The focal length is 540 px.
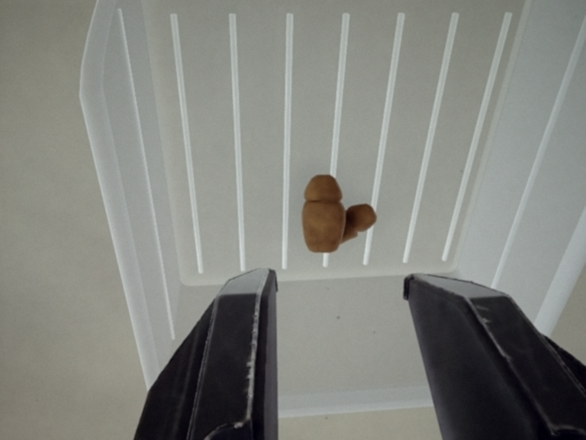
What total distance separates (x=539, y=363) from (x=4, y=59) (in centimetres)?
12.3

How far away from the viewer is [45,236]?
5.98 inches

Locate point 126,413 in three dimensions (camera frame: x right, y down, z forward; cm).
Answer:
(-6.4, 7.4, 20.6)

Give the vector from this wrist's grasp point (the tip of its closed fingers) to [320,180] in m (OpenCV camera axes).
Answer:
(-0.002, -0.025, 0.031)

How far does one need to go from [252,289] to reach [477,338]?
0.105ft

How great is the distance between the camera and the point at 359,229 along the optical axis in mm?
145

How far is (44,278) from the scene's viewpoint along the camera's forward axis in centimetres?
16.1

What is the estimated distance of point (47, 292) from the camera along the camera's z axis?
16.5 centimetres

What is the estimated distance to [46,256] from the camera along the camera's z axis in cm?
15.6

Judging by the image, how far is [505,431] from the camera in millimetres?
62

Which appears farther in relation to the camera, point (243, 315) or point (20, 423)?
point (20, 423)

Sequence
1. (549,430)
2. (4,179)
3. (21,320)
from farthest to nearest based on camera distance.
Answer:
(21,320) → (4,179) → (549,430)

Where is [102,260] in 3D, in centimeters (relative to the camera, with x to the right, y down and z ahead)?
(-5.7, 1.2, 15.9)

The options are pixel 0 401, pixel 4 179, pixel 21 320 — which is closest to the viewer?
pixel 4 179

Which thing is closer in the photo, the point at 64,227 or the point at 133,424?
the point at 64,227

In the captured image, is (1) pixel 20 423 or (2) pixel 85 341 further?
(1) pixel 20 423

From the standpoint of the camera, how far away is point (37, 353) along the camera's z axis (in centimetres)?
18.1

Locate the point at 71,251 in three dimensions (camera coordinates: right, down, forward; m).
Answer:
(-0.064, 0.009, 0.156)

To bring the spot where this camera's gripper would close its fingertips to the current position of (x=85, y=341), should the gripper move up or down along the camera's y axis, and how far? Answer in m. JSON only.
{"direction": "down", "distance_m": 0.026}

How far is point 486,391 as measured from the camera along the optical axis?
67mm

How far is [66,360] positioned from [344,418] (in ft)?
0.369

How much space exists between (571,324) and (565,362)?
0.482 ft

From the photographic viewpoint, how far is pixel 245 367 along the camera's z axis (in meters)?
0.063

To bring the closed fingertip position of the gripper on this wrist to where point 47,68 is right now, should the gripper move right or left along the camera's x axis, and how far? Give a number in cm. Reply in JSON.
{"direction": "left", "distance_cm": 6.6}

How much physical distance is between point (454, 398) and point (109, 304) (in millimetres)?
122

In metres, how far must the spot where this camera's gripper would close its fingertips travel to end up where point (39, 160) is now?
0.085
